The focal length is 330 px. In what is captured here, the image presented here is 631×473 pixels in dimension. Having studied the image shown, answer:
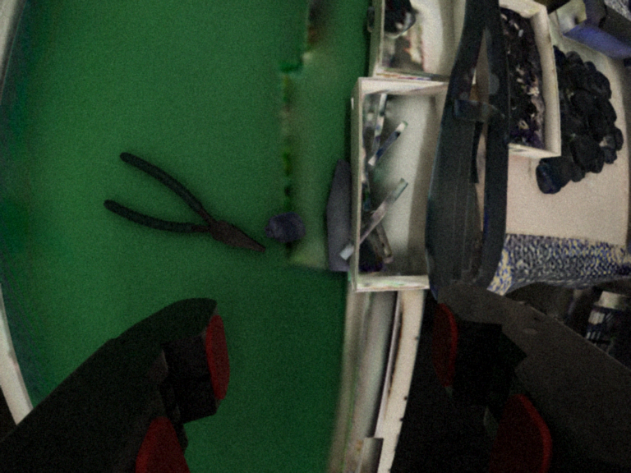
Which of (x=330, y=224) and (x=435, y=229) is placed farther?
(x=330, y=224)

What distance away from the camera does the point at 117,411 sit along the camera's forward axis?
2.42 inches

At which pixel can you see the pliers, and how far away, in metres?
[238,235], 0.256 metres

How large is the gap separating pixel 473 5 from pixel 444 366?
9.74 inches

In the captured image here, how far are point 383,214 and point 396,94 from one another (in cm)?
10.1

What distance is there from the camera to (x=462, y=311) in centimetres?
12.1

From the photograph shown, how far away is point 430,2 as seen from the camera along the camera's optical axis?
229 mm

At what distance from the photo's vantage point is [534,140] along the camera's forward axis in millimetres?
240

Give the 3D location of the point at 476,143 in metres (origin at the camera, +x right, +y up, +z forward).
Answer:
(0.124, 0.071, 0.223)

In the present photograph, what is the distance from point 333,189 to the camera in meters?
0.244

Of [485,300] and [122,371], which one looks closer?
[122,371]

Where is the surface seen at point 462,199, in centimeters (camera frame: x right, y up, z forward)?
(10.6, 2.6, 22.0)

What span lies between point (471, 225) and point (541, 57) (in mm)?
186

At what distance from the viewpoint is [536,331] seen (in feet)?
0.298

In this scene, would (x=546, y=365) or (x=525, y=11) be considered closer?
(x=546, y=365)

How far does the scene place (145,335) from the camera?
0.362 feet

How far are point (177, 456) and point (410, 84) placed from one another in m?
0.245

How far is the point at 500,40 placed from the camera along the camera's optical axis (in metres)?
0.194

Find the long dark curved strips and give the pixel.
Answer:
(442, 211)
